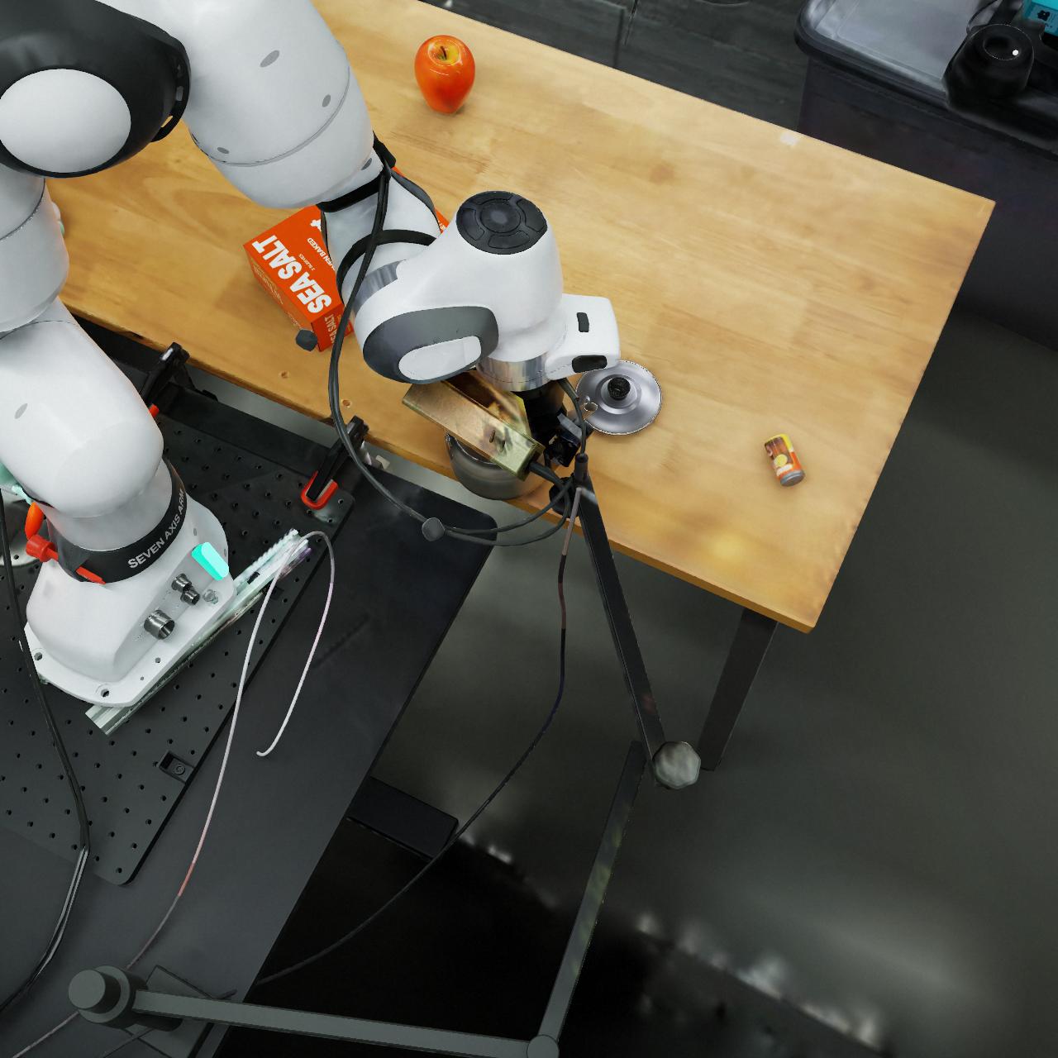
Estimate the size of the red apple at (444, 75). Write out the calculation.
Actual span ~ 9.1 cm
Edges: (444, 34), (444, 113)
Span in pixels = 113 - 34 = 79 px
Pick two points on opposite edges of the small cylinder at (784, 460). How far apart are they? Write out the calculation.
Actual span ~ 5.5 cm
Edges: (773, 436), (795, 484)
Span in pixels = sqrt((795 - 773)**2 + (484 - 436)**2) = 53 px
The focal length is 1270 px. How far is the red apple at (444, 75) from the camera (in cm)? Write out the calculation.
Distance = focal length * actual span / span in pixels = 1270 * 9.1 / 79 = 146.3 cm
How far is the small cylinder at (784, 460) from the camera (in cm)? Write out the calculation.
Distance = focal length * actual span / span in pixels = 1270 * 5.5 / 53 = 131.8 cm
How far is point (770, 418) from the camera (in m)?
1.378
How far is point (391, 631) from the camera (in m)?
1.287
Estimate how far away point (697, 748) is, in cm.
192.7
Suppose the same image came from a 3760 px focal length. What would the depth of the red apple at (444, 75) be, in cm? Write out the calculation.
Distance = focal length * actual span / span in pixels = 3760 * 9.1 / 79 = 433.1 cm
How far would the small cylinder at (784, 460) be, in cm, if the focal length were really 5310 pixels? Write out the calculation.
Distance = focal length * actual span / span in pixels = 5310 * 5.5 / 53 = 551.0 cm
